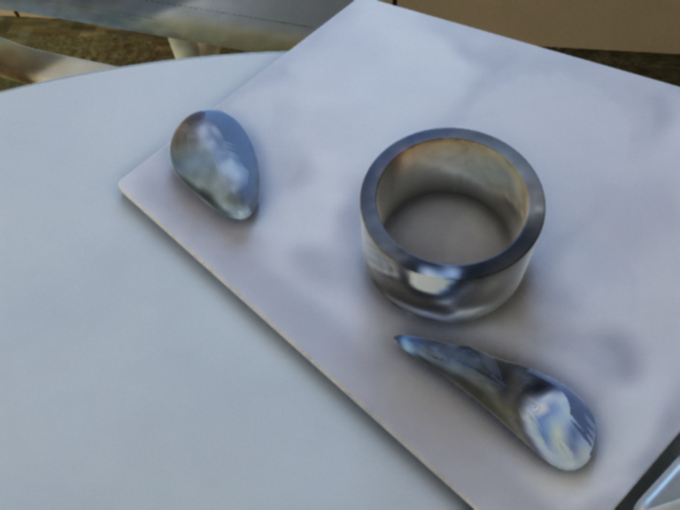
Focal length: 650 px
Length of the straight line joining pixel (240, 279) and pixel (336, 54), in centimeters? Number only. 17.3
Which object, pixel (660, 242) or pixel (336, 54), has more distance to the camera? pixel (336, 54)
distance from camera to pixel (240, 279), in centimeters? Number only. 35.1
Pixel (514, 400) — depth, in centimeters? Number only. 29.5
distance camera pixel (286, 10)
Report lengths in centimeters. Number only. 82.8
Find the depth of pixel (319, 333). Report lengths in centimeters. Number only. 33.3
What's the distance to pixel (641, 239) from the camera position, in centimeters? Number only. 34.8
